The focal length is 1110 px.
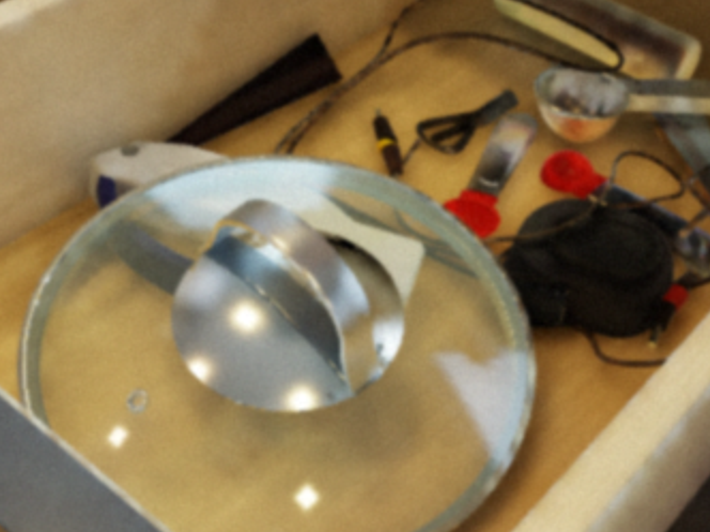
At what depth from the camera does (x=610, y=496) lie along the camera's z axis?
9.85 inches

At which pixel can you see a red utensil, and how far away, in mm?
(484, 184), 461 mm

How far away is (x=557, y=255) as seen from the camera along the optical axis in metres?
0.420

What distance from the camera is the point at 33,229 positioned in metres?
0.437

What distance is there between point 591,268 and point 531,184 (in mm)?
71

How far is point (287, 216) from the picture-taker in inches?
13.42

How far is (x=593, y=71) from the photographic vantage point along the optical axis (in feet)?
1.636

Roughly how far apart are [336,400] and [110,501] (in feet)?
0.461

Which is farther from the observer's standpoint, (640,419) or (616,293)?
(616,293)

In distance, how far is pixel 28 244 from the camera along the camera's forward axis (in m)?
0.431

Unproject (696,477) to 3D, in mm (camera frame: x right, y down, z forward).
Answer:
(110, 68, 355)

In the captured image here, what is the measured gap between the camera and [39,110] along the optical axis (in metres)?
0.408

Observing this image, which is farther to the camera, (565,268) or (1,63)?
(565,268)

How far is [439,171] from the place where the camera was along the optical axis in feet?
1.568

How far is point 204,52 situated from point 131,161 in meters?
0.060

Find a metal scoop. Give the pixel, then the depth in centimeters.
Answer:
(572, 92), 50.6 centimeters

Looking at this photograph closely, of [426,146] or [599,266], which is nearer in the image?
[599,266]

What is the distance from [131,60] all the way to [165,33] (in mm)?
19

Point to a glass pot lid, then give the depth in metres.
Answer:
(386, 345), 0.358 metres

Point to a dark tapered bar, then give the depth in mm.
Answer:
(232, 112), 487 mm

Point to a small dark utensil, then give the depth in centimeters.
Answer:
(486, 114), 50.1 centimeters

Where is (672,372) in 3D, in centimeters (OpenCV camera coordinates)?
(8.0, 2.7, 27.9)
